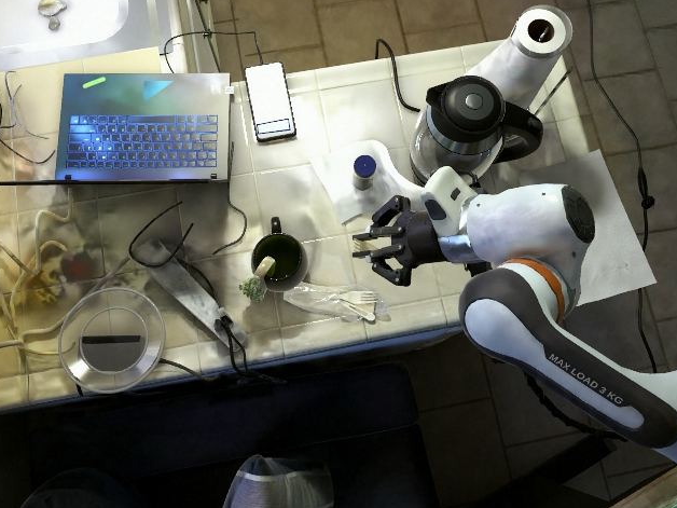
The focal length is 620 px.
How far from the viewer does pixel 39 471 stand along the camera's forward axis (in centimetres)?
138.6

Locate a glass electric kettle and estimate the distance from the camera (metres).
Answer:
(483, 122), 0.981 metres

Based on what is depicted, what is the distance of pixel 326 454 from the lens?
1.579 m

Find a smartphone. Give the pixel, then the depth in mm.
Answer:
(272, 97), 1227 mm

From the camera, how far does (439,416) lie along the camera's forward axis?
6.616ft

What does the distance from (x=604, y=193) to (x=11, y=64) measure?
121.2 cm

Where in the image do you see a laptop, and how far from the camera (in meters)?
[166,110], 1.212 meters

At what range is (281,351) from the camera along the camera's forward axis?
112.7 centimetres

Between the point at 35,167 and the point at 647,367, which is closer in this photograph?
the point at 35,167

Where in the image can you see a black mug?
(288,251)

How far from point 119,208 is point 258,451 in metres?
0.626

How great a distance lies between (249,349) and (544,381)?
60.0 centimetres

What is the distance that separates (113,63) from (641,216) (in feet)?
5.940

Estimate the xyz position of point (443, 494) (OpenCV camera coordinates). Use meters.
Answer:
(0.334, 0.764, 1.963)

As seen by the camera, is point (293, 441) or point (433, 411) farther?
point (433, 411)

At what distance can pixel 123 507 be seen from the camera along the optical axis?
1.319 metres

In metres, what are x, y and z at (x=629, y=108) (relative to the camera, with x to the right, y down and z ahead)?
(1.074, -0.538, 2.279)

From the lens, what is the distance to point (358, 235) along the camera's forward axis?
94.3 cm

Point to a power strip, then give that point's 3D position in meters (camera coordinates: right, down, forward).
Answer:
(180, 290), at (-0.289, 0.067, 1.129)

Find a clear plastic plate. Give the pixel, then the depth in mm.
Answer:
(119, 358), 1092 mm

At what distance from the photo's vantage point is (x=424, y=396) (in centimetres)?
203.0

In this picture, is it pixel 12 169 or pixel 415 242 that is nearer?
pixel 415 242

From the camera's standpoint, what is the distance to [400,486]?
5.122 feet
